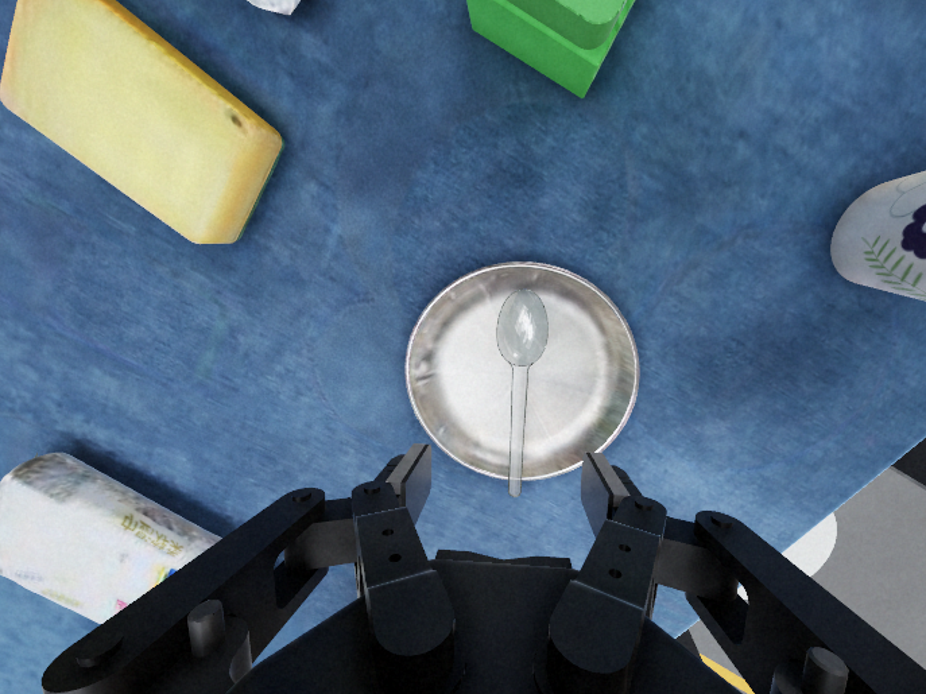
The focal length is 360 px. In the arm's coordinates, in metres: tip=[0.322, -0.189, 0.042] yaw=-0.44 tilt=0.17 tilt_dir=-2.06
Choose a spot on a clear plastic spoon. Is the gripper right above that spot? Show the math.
Clear plastic spoon: at (522, 318)
Spot straight below the gripper: (509, 390)
Gap right in the picture ≈ 0.006 m
Gap up in the picture ≈ 0.047 m
Picture right, in the arm's axes = (cos(yaw), sin(yaw)) = (cos(-0.44), sin(-0.44)) = (0.905, -0.426)
Picture up, in the arm's axes = (-sin(yaw), cos(yaw)) = (0.426, 0.905)
Move = gap right · picture right + gap up · picture up = 0.006 · (0.905, -0.426) + 0.047 · (0.426, 0.905) = (0.025, 0.040) m
Goal = tip + move = (0.322, -0.189) + (0.025, 0.040) = (0.347, -0.149) m
Distance to move = √(0.025² + 0.040²) = 0.047 m
Lined up (within 0.02 m)? 0.047 ≥ 0.02, so no
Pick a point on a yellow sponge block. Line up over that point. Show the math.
Yellow sponge block: at (185, 130)
Spot straight below the gripper: (509, 390)
Gap right in the picture ≈ -0.154 m
Gap up in the picture ≈ 0.137 m
Picture right, in the arm's axes = (cos(yaw), sin(yaw)) = (cos(-0.44), sin(-0.44)) = (0.905, -0.426)
Picture up, in the arm's axes = (-sin(yaw), cos(yaw)) = (0.426, 0.905)
Move = gap right · picture right + gap up · picture up = -0.154 · (0.905, -0.426) + 0.137 · (0.426, 0.905) = (-0.081, 0.190) m
Goal = tip + move = (0.322, -0.189) + (-0.081, 0.190) = (0.241, 0.001) m
Distance to move = √((-0.081)² + 0.190²) = 0.207 m
Lined up to begin with (within 0.02 m)? 0.207 ≥ 0.02, so no
